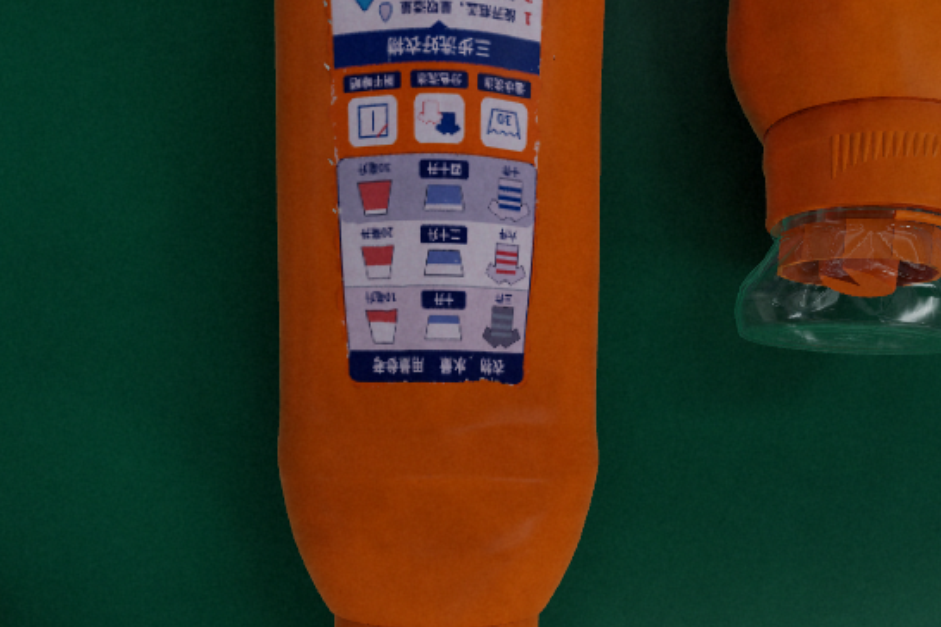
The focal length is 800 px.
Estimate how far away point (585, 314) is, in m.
0.21
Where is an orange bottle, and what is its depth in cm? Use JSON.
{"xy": [466, 403], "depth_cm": 19.3}
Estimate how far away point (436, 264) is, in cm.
19.0
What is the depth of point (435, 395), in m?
0.19
